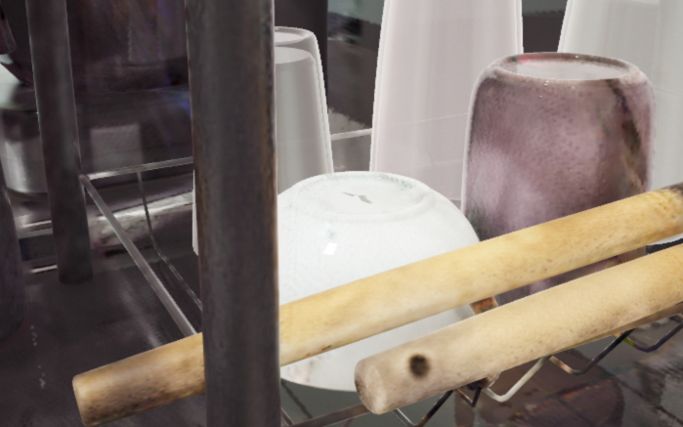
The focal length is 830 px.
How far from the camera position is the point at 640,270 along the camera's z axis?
9.60 inches

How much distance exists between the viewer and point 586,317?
0.746 feet

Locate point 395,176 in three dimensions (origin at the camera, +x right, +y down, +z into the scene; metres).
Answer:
(0.021, -0.014, 0.319)

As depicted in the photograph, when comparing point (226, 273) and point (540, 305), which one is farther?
point (540, 305)

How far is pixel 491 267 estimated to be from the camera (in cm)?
24.2

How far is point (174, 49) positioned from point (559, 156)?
10.57 inches

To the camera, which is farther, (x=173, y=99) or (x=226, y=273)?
(x=173, y=99)

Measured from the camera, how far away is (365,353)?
0.272 m

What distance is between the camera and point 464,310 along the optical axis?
0.930 feet

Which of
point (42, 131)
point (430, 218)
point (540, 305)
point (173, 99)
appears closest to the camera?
point (540, 305)

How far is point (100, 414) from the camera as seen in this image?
206mm

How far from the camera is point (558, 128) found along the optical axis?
285mm

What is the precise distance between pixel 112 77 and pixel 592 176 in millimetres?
295

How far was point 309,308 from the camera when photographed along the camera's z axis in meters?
0.225

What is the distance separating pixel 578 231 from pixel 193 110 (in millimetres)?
140

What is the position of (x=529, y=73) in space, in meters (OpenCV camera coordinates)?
(0.069, -0.051, 0.308)

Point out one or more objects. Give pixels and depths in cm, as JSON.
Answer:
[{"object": "utensil", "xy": [387, 297], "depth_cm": 23.0}, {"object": "wooden utensils", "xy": [531, 337], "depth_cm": 21.7}, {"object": "black dish rack", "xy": [228, 196], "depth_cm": 16.0}]

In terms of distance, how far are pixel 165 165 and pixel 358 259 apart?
0.168 m
